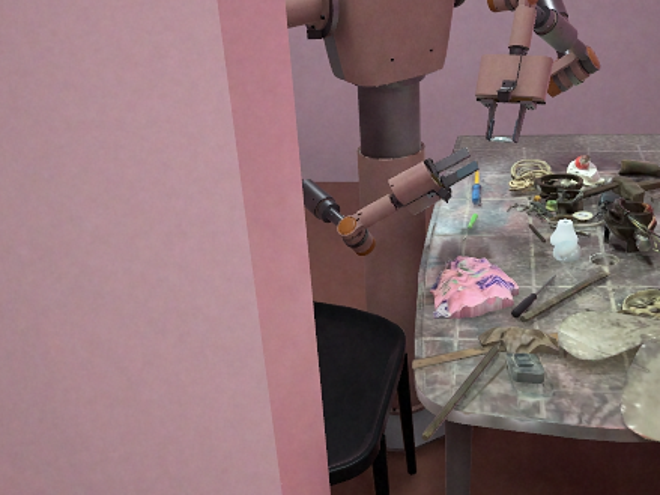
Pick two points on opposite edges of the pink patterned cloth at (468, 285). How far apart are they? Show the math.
True span: about 16.5 cm
Endpoints: (430, 290), (513, 281)
Span in pixels = sqrt((513 - 430)^2 + (290 - 281)^2) = 83 px
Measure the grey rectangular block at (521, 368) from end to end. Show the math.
True span: about 5.9 cm
Endpoints: (508, 368), (544, 368)
Span in pixels = 544 - 508 = 36 px
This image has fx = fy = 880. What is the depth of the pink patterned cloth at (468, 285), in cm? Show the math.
Distance from the camera = focal length * true span / span in pixels = 880 * 16.5 / 83 = 174.9 cm
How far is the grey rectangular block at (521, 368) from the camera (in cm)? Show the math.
Distance from the camera = focal length * true span / span in pixels = 880 * 5.9 / 36 = 144.2 cm
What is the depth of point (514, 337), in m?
1.583
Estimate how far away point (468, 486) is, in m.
1.745
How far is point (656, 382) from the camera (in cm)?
141.3
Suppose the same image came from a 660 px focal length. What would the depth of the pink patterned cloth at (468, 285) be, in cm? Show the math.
Distance from the camera = focal length * true span / span in pixels = 660 * 16.5 / 83 = 131.2 cm
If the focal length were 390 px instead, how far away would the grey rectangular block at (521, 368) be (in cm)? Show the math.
Distance from the camera = focal length * true span / span in pixels = 390 * 5.9 / 36 = 63.9 cm
